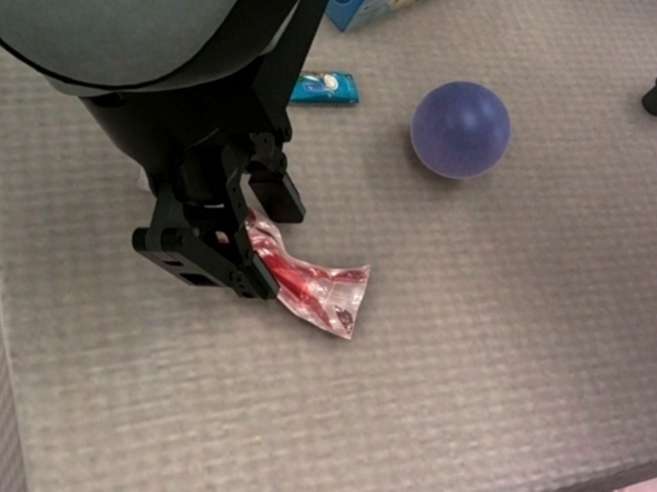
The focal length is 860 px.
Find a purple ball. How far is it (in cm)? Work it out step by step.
Location: (448, 141)
Opposite edges: (425, 164), (496, 94)
Size in pixels = √((496 − 425)² + (164 − 94)²) = 100 px
Actual size ≈ 6.2 cm
Depth = focal length × actual size ÷ size in pixels = 860 × 6.2 ÷ 100 = 53.3 cm
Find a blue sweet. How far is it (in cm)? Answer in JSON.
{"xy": [322, 90], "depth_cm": 57.6}
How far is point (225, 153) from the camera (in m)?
0.412
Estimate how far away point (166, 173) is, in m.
0.396
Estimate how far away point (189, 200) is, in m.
0.404
